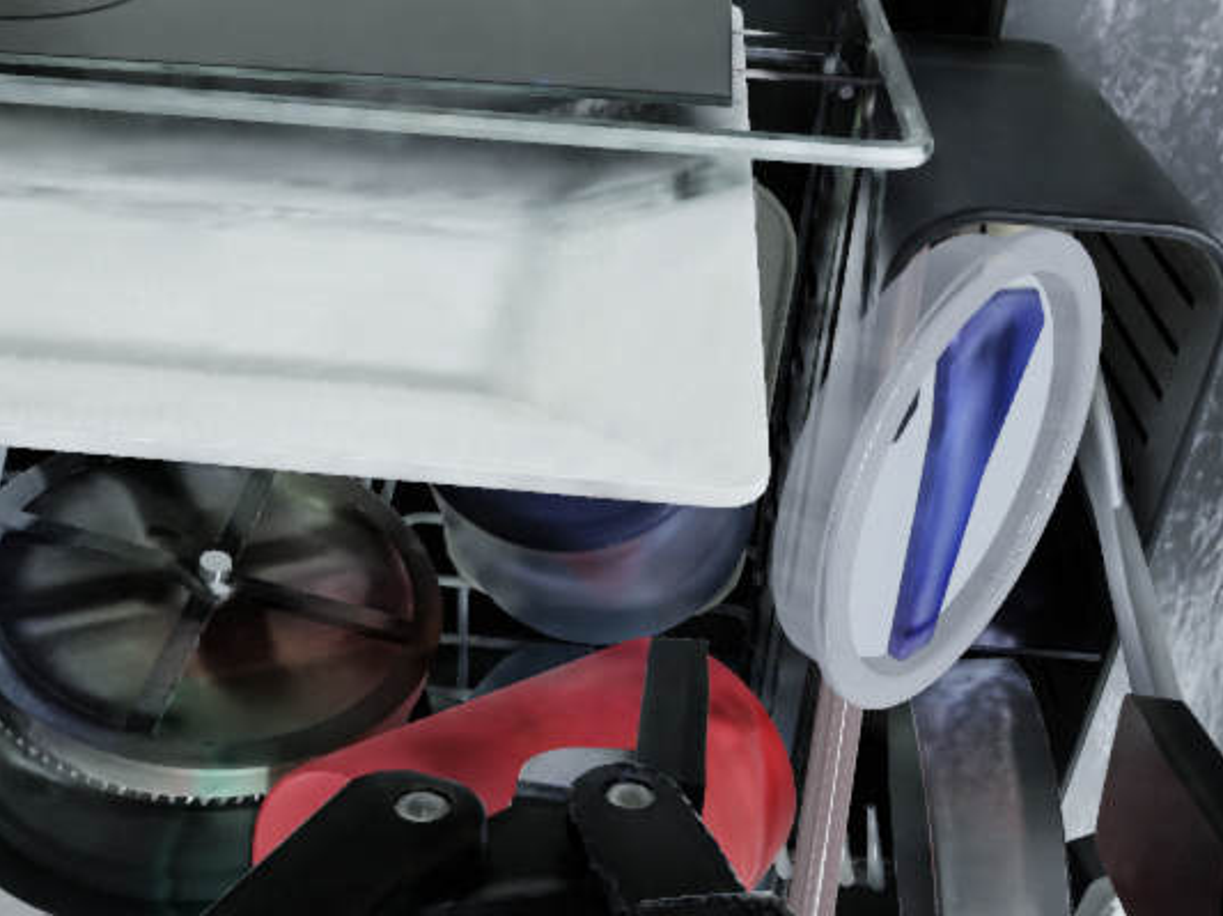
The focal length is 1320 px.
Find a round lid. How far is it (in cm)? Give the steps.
Position in the image: (955, 448)
Endpoints: (828, 684), (1039, 227)
Span in the image = sqrt((1039 - 828)^2 + (684 - 227)^2) = 503 px
Actual span ≈ 8.3 cm
Distance from the camera = focal length * actual span / span in the image = 1320 * 8.3 / 503 = 21.8 cm
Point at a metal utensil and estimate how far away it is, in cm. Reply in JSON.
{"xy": [1104, 460], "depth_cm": 26.3}
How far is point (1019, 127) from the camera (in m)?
0.256
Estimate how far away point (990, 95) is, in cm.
27.2
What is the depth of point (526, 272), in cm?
21.0
